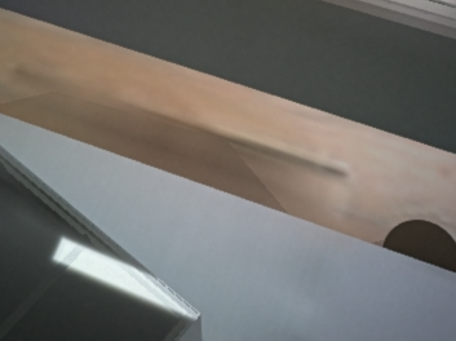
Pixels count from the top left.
[request] Quick check: fingertips to the point at [358, 291], along the approach axis, how far (centimeters)? Tell me briefly.
[reply] The approach depth from the fingertips to the point at [358, 291] is about 31.9 centimetres.
[request] Does the point at [358, 291] appear on the left or right relative to the tool tip? Tell me briefly.
[reply] Compared with the jaws, the point at [358, 291] is off to the right.
[request] gripper to the point at [452, 331]: go left or go right? Tell me briefly.
[reply] To line up with the point at [452, 331], the gripper must shift right.
